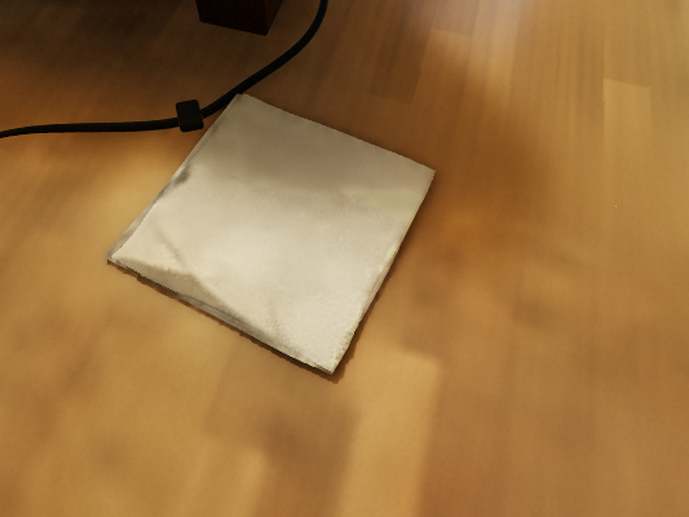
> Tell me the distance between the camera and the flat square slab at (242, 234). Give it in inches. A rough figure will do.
18
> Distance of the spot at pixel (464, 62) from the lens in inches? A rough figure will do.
24
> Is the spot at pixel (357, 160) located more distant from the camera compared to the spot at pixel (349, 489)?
Yep
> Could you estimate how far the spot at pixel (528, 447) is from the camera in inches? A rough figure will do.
16
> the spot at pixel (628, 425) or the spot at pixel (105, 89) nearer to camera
spot at pixel (628, 425)
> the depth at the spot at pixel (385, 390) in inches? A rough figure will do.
16
